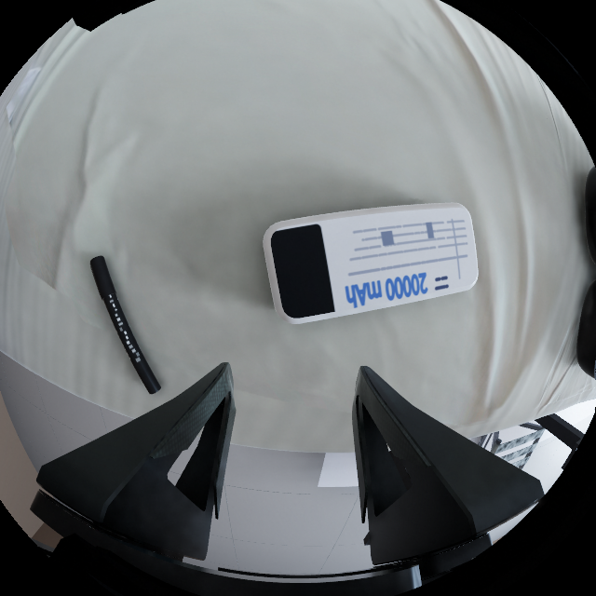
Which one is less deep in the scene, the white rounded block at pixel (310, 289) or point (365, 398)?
Point (365, 398) is in front.
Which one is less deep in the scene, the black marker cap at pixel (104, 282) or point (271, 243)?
Point (271, 243) is in front.
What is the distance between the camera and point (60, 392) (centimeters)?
Approximately 78.7 centimeters.
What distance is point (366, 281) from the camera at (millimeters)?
About 152 millimeters from the camera.
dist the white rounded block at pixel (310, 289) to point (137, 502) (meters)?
About 0.136 meters.
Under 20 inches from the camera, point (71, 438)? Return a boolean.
false
